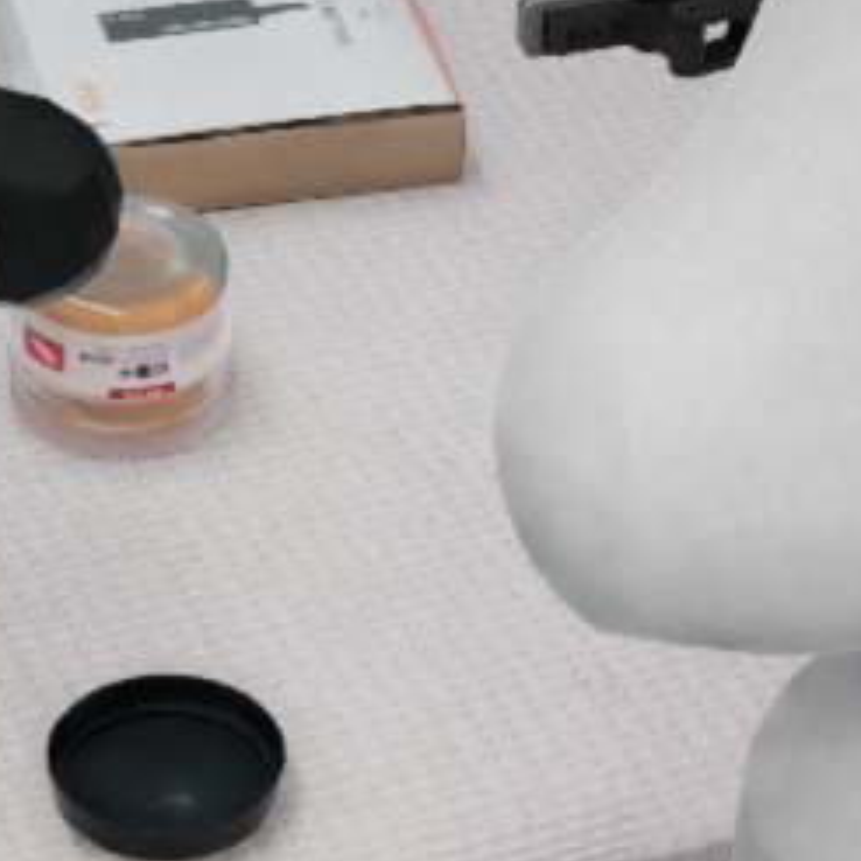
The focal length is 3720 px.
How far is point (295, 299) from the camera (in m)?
1.524
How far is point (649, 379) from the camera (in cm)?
84.9
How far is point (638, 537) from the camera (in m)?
0.853
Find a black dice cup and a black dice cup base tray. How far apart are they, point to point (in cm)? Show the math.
Black dice cup: at (36, 253), depth ≈ 120.5 cm
Black dice cup base tray: at (173, 806), depth ≈ 126.5 cm
Offset in the image plane ≈ 19.0 cm
Depth offset = 126.5 - 120.5 = 6.0 cm
Distance = sqrt(offset in the image plane^2 + depth offset^2) = sqrt(19.0^2 + 6.0^2) = 19.9 cm
